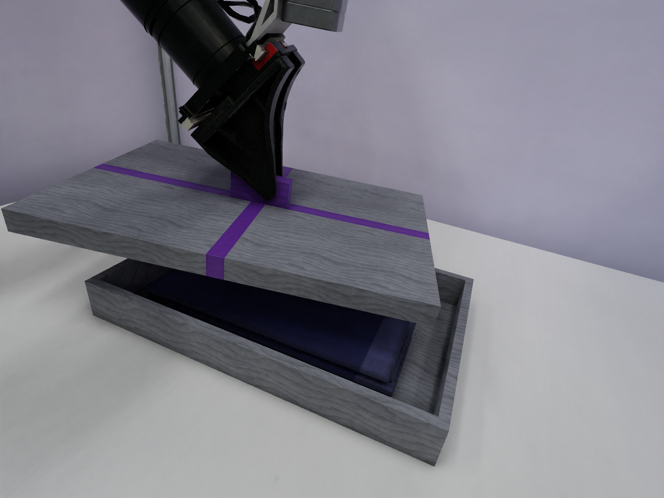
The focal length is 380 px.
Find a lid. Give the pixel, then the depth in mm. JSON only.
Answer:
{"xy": [147, 217], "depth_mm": 309}

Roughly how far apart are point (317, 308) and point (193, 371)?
12.2cm

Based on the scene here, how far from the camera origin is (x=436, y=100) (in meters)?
0.581

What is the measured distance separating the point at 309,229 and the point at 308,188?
0.305 ft

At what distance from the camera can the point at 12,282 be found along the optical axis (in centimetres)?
38.6

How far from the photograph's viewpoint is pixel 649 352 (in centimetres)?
39.8

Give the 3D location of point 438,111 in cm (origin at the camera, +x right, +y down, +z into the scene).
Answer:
(16.4, -21.2, 58.6)

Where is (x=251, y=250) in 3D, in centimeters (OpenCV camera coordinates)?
(-6.2, 0.1, 29.2)

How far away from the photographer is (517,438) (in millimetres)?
291

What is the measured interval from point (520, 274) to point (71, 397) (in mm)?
508

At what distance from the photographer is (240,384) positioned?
307 millimetres

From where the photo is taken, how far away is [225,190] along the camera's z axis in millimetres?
377

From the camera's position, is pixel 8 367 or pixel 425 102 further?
pixel 425 102

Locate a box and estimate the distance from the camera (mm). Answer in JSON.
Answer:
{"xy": [361, 408], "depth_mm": 267}

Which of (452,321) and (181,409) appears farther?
(452,321)

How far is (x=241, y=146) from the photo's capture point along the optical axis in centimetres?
32.3

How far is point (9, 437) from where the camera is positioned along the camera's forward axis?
250 mm

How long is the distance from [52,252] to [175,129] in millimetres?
440

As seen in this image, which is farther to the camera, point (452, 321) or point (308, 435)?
point (452, 321)
